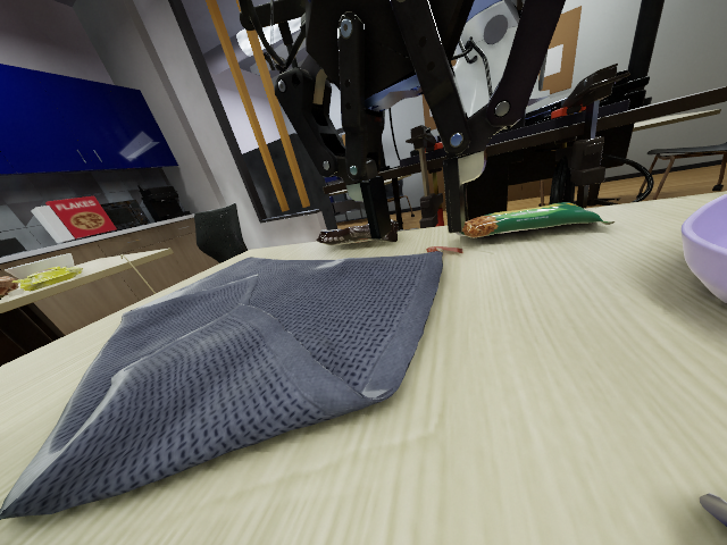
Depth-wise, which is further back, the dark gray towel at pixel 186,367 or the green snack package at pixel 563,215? The green snack package.
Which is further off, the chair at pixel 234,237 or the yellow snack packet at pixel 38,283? The chair.
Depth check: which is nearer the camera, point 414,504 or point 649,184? Point 414,504.
